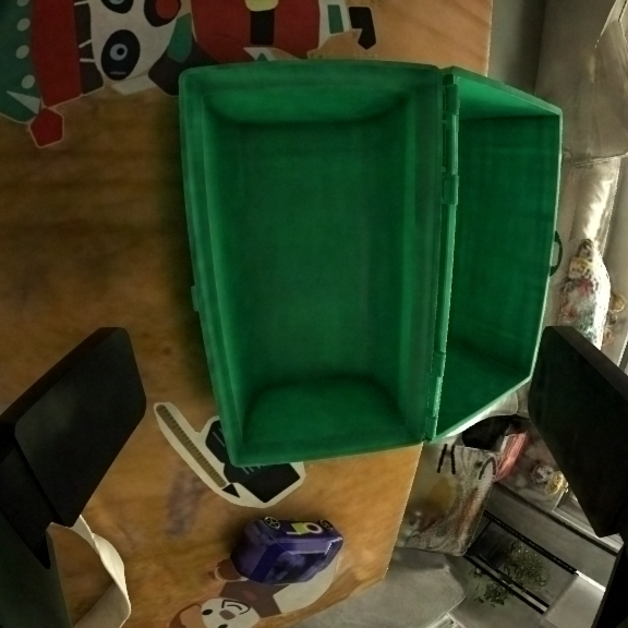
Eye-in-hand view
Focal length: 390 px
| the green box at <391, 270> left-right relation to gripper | Right |
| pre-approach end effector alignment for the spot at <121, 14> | 2.8 in left, 3.9 in up |
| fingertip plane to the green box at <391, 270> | 2.4 in |
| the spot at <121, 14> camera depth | 3.3 in |
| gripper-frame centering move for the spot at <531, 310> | 3.6 in right, 1.0 in down |
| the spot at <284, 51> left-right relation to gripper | Left |
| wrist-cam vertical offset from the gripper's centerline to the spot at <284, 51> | 3.4 in up |
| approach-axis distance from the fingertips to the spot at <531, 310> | 3.5 in |
